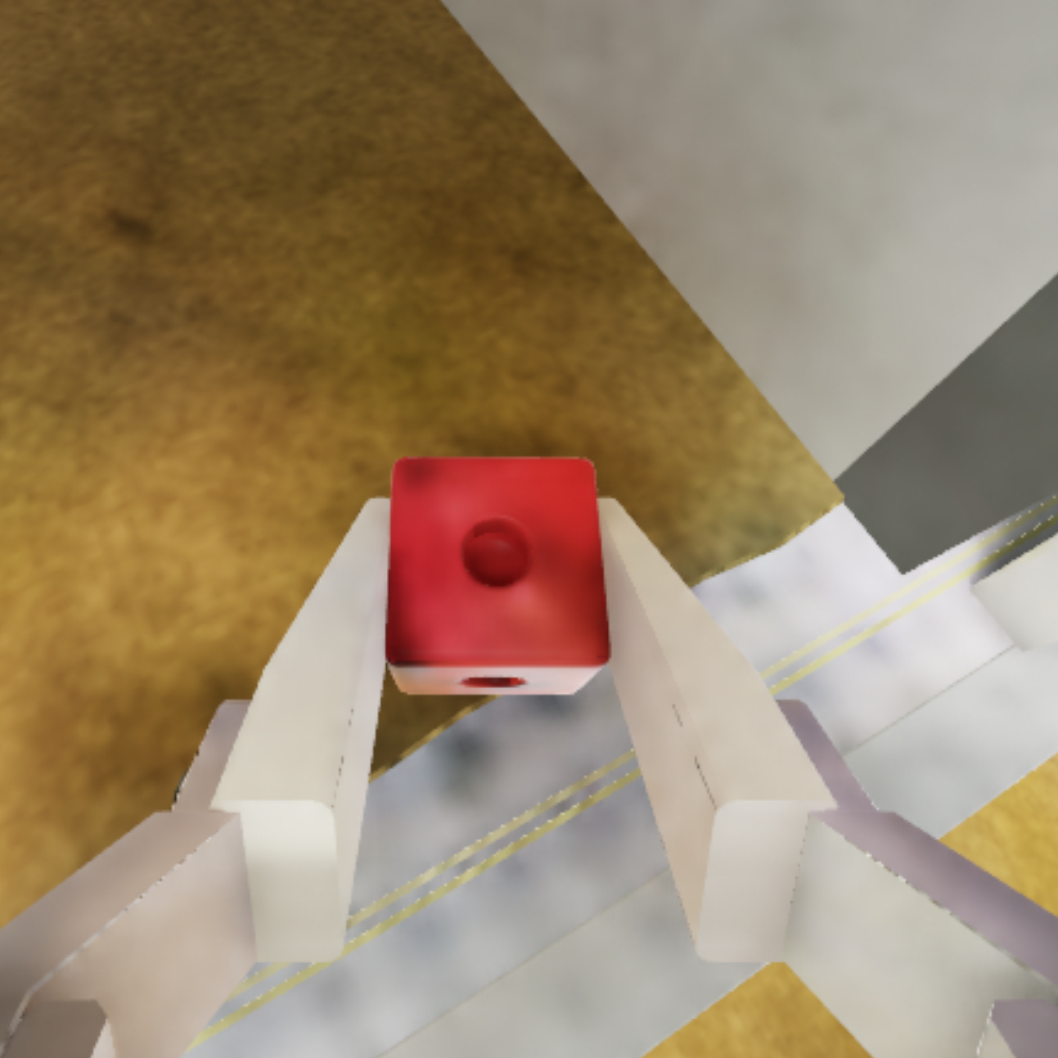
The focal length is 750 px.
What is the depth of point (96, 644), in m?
0.15
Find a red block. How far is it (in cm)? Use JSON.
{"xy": [524, 605], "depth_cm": 11.3}
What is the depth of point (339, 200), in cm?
20.9
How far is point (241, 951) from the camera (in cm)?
6.9
